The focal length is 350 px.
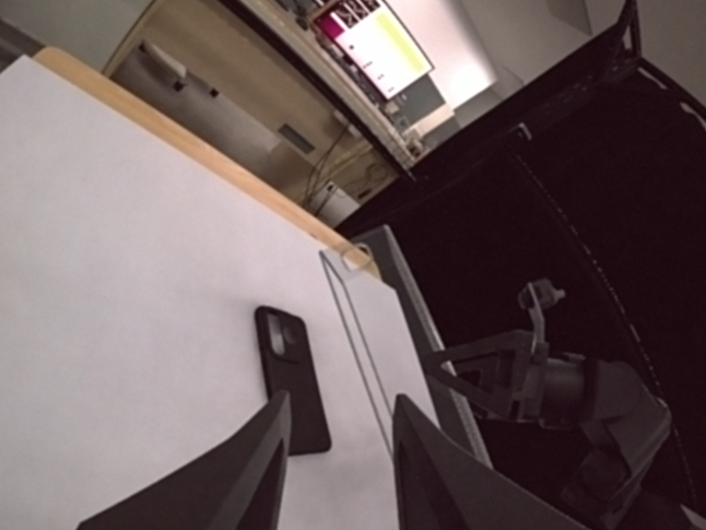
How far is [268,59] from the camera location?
125.3 centimetres

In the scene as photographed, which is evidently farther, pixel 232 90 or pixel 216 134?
pixel 216 134

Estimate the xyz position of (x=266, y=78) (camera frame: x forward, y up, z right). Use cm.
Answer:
(131.8, 79.1, -35.7)

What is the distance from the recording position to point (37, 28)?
73.2 centimetres

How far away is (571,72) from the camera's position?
4.187 feet

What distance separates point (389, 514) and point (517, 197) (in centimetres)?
142.7

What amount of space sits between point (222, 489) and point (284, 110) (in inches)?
63.89

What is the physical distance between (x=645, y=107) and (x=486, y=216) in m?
0.998

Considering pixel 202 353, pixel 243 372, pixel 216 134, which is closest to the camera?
pixel 202 353

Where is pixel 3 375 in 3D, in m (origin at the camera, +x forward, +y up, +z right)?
(0.130, -0.067, -0.208)

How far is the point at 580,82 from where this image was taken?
4.108 feet

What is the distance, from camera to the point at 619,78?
118.4 centimetres

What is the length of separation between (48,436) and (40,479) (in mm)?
28

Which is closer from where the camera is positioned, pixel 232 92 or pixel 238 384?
pixel 238 384

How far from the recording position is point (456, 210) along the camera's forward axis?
1.687 metres

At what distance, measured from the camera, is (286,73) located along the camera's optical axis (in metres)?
1.327

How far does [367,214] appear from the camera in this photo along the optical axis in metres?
1.754
